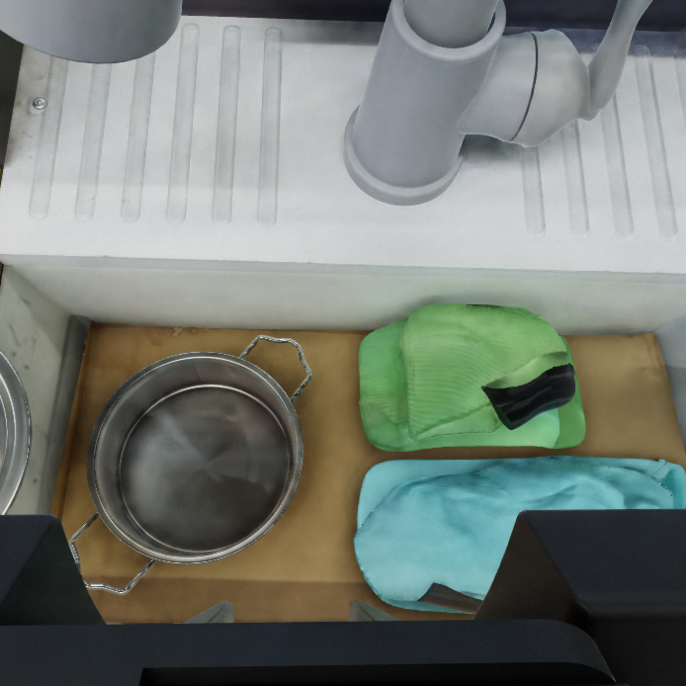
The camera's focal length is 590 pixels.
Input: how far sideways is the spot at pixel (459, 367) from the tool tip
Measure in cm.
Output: right 7.5 cm
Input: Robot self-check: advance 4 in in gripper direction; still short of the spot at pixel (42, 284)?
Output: yes
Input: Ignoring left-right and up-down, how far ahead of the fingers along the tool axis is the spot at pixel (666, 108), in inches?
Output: 6.5 in
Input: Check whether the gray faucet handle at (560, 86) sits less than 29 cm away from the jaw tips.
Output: yes
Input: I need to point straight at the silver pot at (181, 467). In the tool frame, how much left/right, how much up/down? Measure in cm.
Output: left 5.6 cm, down 5.6 cm
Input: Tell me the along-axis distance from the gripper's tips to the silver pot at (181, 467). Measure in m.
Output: 0.136 m
